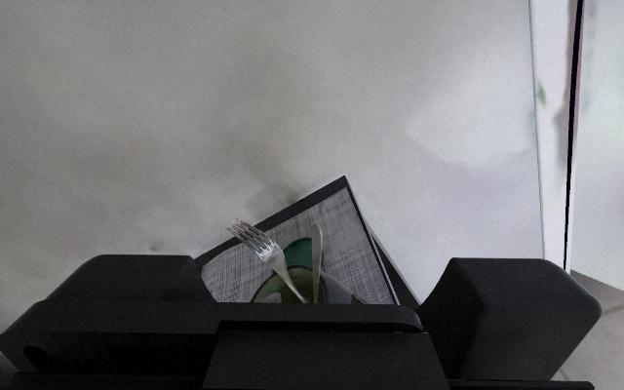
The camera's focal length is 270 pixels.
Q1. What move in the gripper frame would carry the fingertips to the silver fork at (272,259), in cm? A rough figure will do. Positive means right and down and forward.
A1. (-4, 5, 9)

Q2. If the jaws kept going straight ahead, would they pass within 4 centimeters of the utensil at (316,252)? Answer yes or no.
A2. yes

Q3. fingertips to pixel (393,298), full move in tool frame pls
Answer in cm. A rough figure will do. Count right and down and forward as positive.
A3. (9, 12, 10)

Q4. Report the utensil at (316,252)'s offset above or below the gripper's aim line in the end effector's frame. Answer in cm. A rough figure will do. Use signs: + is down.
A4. 2

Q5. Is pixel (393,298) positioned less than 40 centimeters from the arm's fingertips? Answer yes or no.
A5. yes

